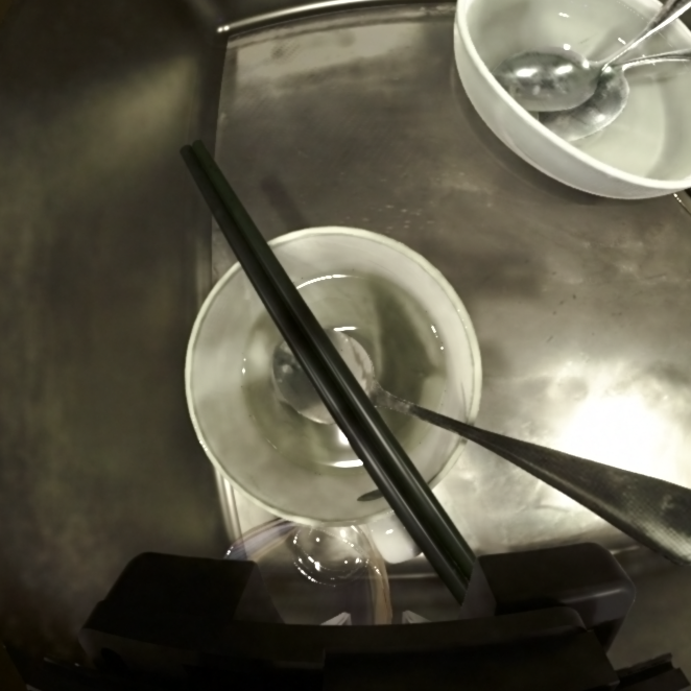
> How far ahead of the fingertips is the white bowl at (558, 94), measured along the gripper's pointing direction? [m] Tell me briefly.
0.078 m or so.
> Please estimate the fingertips' distance from the surface at (72, 282). [m] Tell me briefly.
I'd put it at 0.182 m.
> How far should you strafe to line up with the white bowl at (558, 94)? [m] Tell me briefly.
Roughly 0.093 m to the right for the white bowl at (558, 94).
